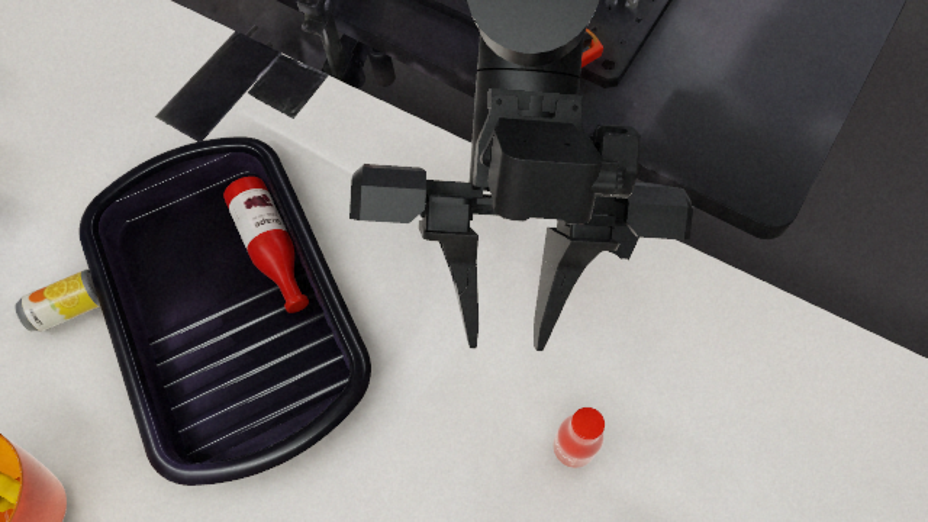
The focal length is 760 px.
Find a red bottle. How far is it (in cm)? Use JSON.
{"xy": [279, 260], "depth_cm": 53.7}
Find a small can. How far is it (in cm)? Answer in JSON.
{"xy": [81, 292], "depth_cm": 53.5}
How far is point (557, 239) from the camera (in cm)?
43.6
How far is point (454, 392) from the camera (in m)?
0.523
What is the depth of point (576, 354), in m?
0.531
